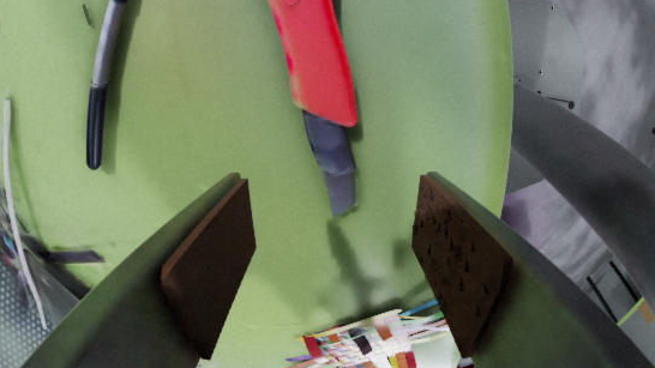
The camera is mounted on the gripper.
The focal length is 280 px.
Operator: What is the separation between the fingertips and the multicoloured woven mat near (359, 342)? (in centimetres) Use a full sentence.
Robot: The multicoloured woven mat near (359, 342) lies roughly 29.2 centimetres from the fingertips.
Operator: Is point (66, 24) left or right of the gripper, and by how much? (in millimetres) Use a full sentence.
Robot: The lateral move that lines the hand up with point (66, 24) is 159 millimetres to the left.
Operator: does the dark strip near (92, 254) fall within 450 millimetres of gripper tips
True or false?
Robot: True.
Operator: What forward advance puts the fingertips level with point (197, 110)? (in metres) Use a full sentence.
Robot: The axial distance from the jaws to point (197, 110) is 0.069 metres.
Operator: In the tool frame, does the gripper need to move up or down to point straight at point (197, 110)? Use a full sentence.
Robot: In the end effector's frame, the vertical direction toward point (197, 110) is up.
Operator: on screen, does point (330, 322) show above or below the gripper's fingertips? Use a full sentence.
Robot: Point (330, 322) appears below the gripper's fingertips in the image.
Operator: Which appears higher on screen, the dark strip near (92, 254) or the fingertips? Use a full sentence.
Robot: In the frame, the fingertips appear higher than the dark strip near (92, 254).
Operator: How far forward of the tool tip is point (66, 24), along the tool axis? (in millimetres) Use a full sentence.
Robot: Depth-wise, along the approach, point (66, 24) lies in front of the fingers by 41 millimetres.
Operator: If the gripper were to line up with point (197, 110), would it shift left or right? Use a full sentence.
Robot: For alignment with point (197, 110), the direction of travel is left.
